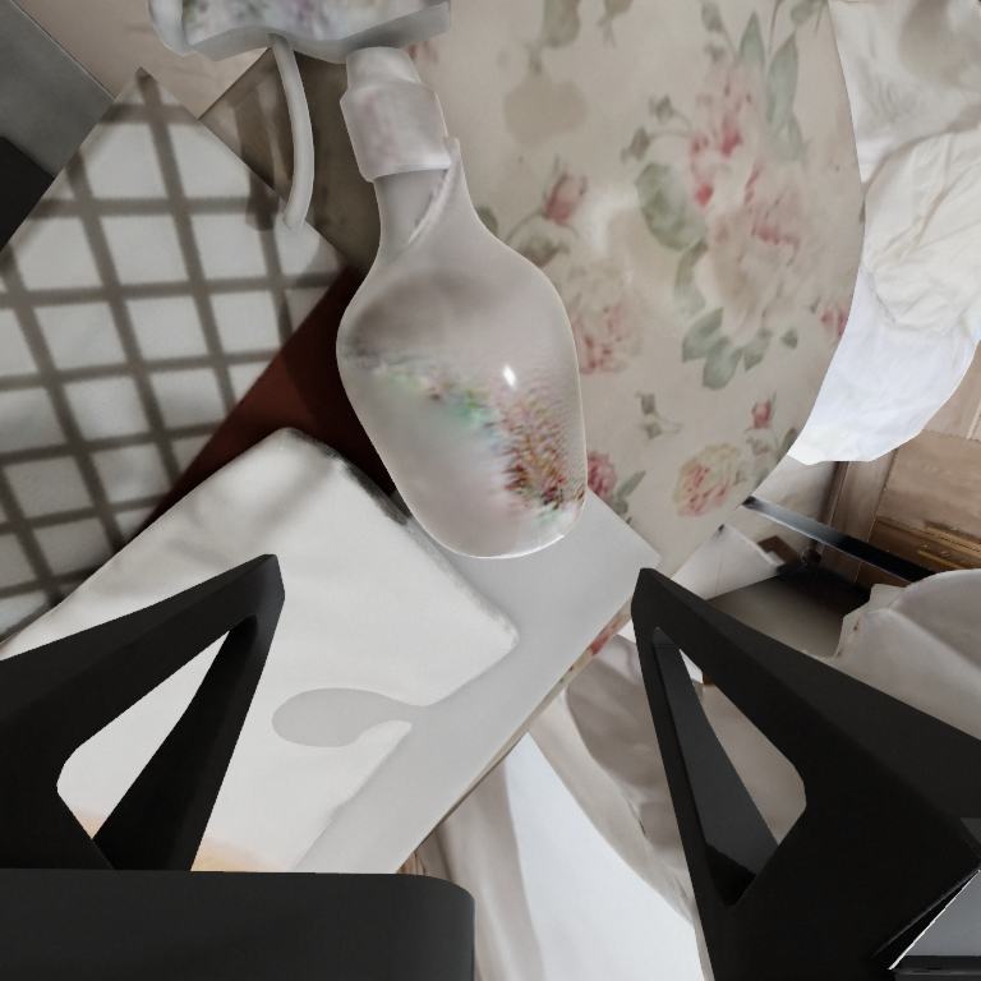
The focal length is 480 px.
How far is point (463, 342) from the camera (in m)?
0.147
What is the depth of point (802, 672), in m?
0.069
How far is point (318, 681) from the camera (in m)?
0.257
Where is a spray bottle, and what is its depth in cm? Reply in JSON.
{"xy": [436, 367], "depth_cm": 14.9}
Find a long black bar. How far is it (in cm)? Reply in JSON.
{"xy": [892, 565], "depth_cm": 41.8}
